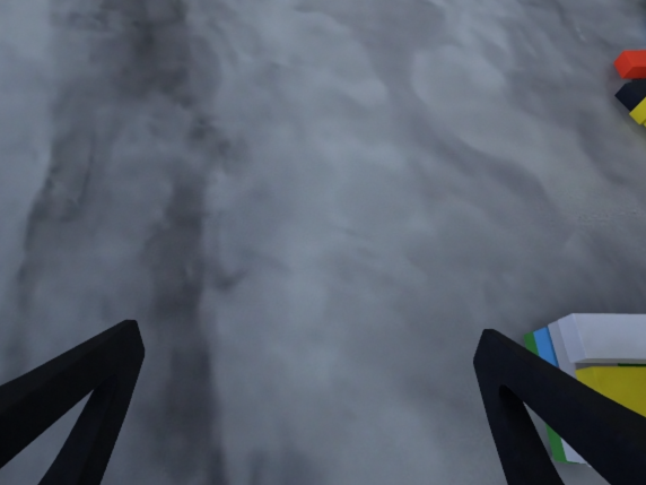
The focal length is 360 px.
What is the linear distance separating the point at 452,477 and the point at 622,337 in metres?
0.08

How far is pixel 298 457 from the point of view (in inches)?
6.06

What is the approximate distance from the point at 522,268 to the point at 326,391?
118 millimetres

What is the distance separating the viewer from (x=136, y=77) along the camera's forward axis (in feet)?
0.83

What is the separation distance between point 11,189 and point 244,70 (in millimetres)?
166

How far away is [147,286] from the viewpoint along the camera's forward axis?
18.6 cm

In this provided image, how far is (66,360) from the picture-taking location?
0.256 ft

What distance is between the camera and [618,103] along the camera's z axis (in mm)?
244

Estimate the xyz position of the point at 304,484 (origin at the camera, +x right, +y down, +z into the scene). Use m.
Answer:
(-0.008, 0.098, 0.150)

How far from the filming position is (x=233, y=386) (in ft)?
0.54

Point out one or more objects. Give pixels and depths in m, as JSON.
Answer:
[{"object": "white block", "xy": [645, 347], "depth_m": 0.134}]

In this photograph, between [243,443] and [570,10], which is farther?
[570,10]

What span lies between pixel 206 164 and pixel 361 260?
0.11 m

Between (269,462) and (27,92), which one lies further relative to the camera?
(27,92)

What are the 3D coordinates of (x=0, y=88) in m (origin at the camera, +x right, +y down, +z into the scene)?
(-0.230, -0.109, 0.249)

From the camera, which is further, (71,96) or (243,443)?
(71,96)

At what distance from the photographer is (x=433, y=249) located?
0.645 feet

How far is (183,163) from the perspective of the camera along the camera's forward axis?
22.1 centimetres
